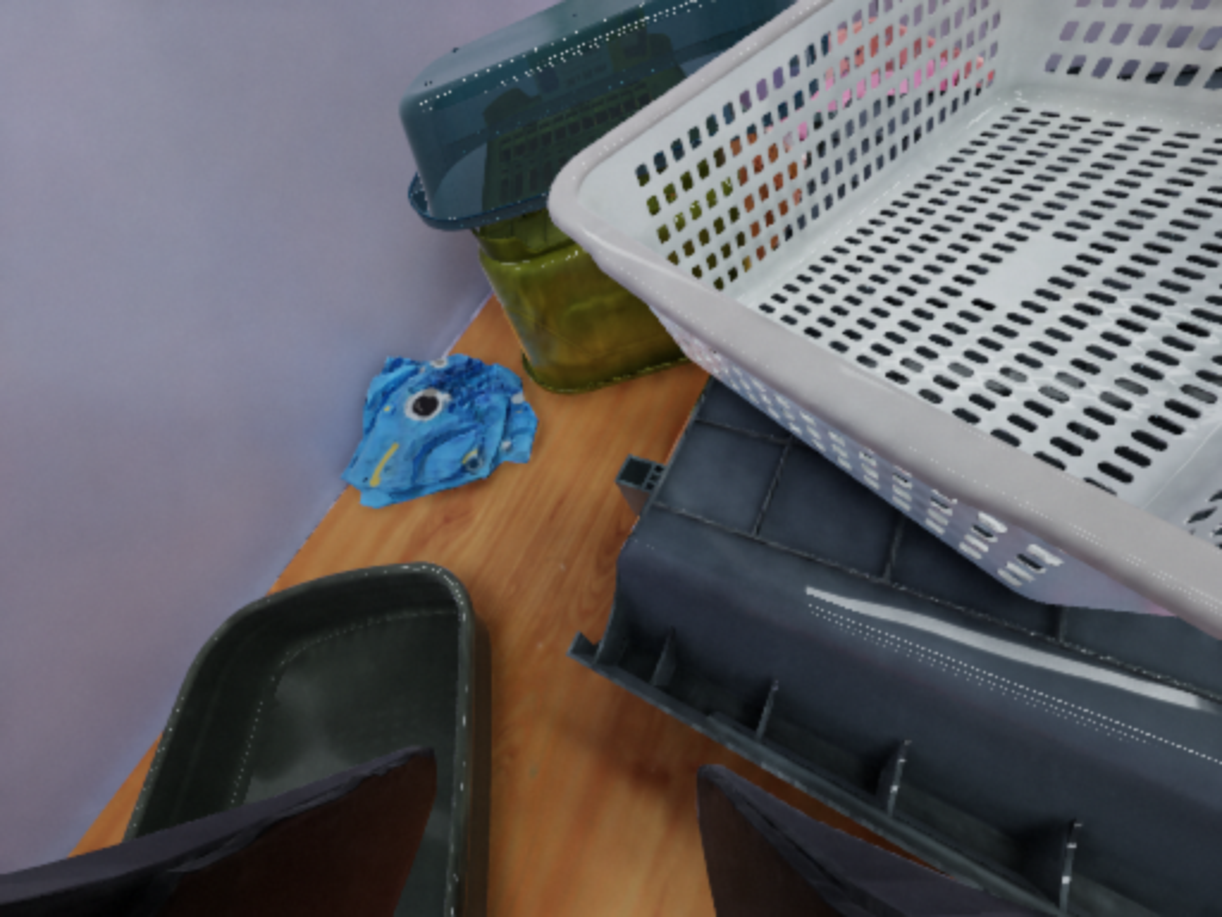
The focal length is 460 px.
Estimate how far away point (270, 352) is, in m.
0.46
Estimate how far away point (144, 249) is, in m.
0.37
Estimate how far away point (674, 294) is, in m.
0.14
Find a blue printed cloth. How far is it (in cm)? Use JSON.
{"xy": [414, 452], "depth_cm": 49.8}
